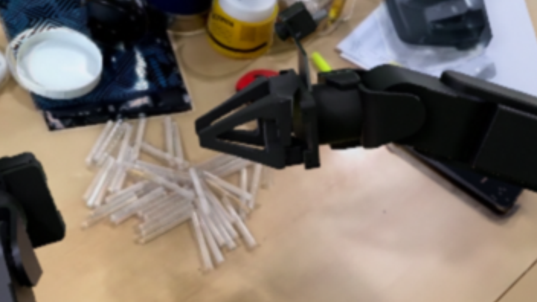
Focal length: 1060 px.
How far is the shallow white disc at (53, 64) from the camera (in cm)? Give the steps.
Actual size ≈ 9.9 cm
Edges: (17, 64), (102, 64)
Size in the image = 102 - 17 = 85 px
Depth = focal length × actual size / size in the image = 1060 × 9.9 / 85 = 123.5 cm
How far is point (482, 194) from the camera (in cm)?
119.0
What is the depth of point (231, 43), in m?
1.29
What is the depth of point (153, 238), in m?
1.09
